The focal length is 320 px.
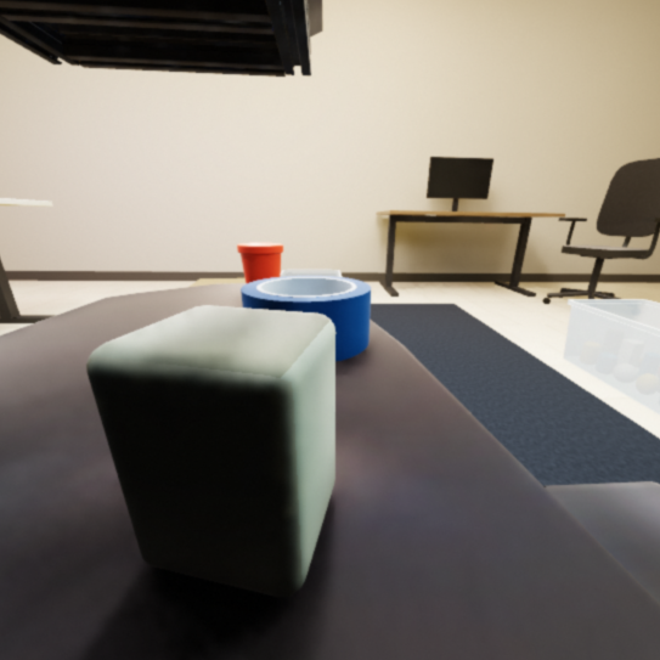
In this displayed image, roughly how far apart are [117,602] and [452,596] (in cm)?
9.1

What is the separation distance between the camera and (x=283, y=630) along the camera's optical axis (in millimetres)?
79

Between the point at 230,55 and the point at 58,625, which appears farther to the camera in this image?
the point at 230,55

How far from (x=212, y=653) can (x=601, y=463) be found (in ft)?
3.85

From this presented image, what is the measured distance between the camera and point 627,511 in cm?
15.1

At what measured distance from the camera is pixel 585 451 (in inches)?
35.90

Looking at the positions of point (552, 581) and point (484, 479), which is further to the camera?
point (484, 479)

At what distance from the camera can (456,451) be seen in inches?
5.45

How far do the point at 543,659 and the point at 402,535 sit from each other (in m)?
0.04

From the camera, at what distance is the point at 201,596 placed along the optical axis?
87 mm

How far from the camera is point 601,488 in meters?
0.17

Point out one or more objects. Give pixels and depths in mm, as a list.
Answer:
- off-white rounded block [180, 421]: 69 mm

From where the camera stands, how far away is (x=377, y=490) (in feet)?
0.39

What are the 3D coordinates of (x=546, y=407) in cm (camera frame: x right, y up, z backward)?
(81.5, -29.4, -113.6)

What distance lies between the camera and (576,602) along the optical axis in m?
0.08

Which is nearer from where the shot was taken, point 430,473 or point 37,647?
point 37,647

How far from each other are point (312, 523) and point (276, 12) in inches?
9.42

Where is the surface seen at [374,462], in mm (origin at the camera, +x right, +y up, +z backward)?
(20, -57, -133)
